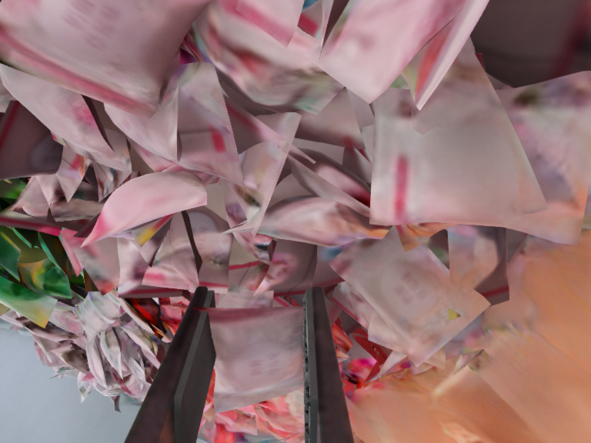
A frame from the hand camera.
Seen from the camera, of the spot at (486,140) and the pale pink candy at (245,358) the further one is the pale pink candy at (245,358).
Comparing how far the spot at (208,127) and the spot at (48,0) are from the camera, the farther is the spot at (208,127).
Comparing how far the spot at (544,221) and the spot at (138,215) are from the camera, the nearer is the spot at (544,221).
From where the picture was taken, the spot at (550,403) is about 21.7 cm away.
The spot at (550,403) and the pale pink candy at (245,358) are 16.5 cm apart.
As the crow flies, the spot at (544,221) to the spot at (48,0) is 13.3 cm.
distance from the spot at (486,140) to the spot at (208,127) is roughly 7.9 cm
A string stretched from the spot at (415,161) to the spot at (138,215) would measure 8.6 cm.
